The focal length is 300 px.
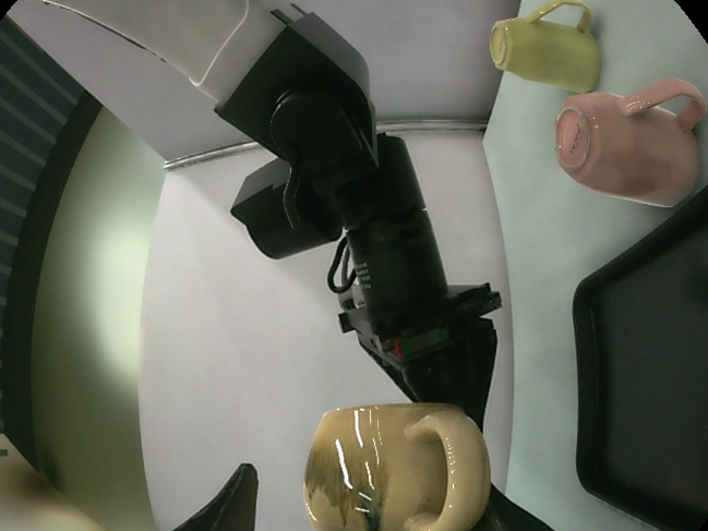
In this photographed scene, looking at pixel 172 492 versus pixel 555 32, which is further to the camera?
pixel 172 492

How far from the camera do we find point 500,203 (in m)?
0.598

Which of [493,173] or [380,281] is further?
[493,173]

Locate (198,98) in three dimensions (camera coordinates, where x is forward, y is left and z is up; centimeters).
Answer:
(56.9, 36.7, 40.5)

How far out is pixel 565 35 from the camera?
18.7 cm

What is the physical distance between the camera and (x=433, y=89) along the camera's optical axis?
0.582 metres

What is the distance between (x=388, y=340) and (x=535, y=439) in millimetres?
447

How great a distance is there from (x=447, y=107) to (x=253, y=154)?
52.8cm

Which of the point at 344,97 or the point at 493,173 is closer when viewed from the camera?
the point at 344,97

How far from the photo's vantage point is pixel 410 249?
16.8 cm

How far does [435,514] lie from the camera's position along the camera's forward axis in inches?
3.54

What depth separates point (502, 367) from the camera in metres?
0.536

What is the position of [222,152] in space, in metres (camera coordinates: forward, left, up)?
(0.751, 0.372, 0.327)

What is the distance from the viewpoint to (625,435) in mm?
173

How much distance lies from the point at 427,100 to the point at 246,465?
0.734 metres

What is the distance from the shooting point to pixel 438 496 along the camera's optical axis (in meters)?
0.096

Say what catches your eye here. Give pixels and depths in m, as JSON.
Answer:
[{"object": "yellow green mug", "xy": [549, 64], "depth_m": 0.211}, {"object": "pink mug", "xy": [606, 131], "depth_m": 0.125}, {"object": "tan round mug", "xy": [386, 485], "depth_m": 0.100}]

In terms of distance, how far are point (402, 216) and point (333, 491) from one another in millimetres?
155
